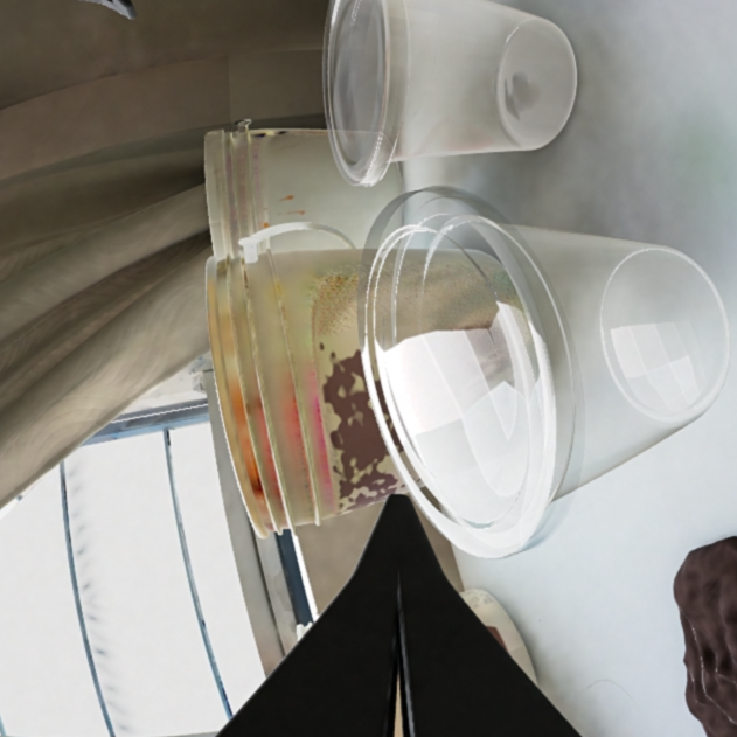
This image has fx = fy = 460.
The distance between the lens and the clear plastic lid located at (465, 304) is 12.0 cm.
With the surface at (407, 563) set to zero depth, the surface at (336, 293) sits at 17.6 cm.
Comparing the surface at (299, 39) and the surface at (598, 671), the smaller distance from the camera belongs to the surface at (598, 671).
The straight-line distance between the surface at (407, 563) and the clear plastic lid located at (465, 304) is 7.2 cm.
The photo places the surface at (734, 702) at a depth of 10.8 cm.
